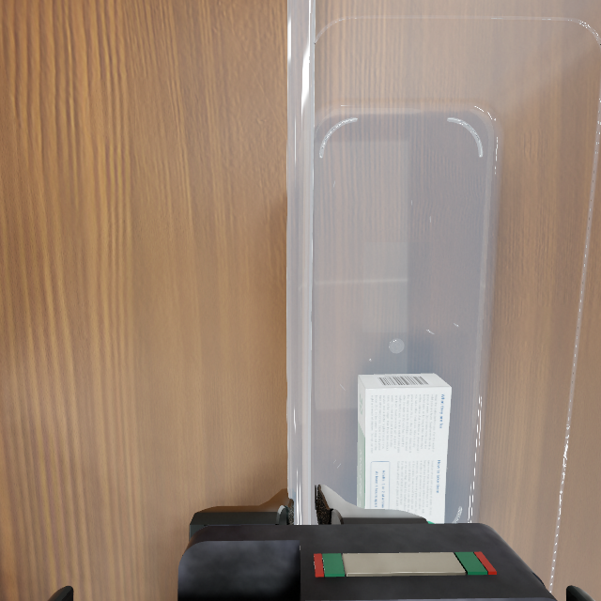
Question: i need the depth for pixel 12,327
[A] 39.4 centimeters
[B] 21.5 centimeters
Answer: [B] 21.5 centimeters

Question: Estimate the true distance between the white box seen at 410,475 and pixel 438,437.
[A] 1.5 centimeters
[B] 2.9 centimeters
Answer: [B] 2.9 centimeters

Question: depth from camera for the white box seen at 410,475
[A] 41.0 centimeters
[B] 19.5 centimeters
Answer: [B] 19.5 centimeters

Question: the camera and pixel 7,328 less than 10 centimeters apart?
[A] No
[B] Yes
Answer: [A] No

